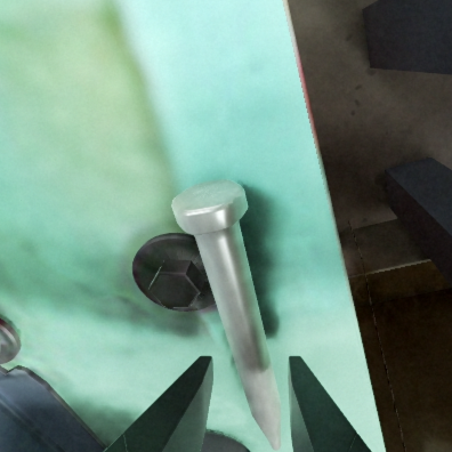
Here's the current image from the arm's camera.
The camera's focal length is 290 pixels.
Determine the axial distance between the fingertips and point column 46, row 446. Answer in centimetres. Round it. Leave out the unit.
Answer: 3
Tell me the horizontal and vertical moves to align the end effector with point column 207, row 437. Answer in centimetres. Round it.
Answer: left by 2, then down by 5
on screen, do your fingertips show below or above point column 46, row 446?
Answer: above
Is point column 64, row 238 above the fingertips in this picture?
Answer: yes
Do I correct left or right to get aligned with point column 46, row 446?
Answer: left
